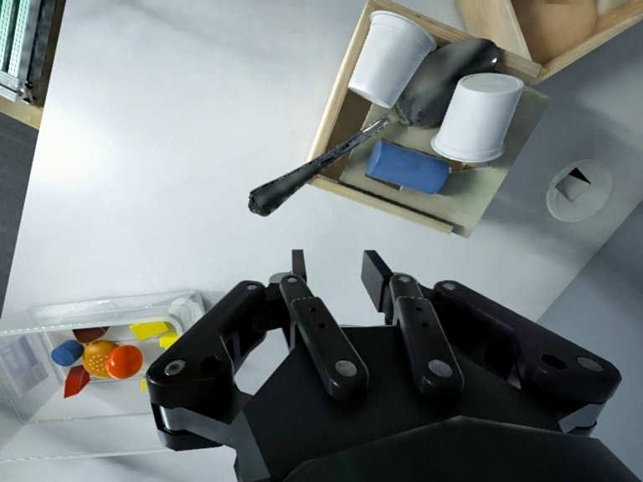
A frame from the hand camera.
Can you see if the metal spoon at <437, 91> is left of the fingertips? No.
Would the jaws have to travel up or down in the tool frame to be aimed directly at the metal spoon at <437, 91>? Up.
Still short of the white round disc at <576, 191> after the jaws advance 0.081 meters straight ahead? Yes.
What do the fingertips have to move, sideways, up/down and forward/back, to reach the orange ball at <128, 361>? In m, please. 0.271 meters left / 0.234 meters down / 0.165 meters forward.
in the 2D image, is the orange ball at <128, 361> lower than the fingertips Yes.
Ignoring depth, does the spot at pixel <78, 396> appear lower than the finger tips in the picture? Yes.
